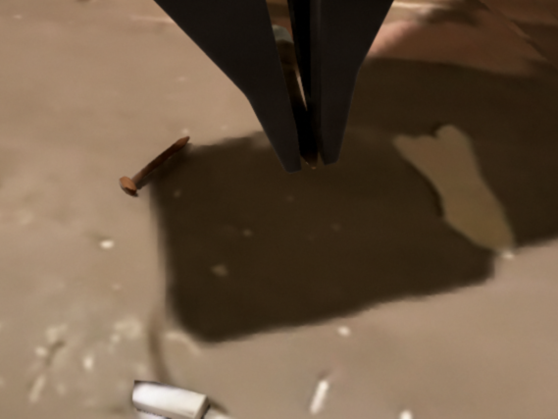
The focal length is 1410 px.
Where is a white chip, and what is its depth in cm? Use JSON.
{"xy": [169, 399], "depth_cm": 31.6}
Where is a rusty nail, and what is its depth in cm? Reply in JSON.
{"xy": [127, 188], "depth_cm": 37.9}
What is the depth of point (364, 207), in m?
0.361
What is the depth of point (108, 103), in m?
0.414
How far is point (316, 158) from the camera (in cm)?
30.0
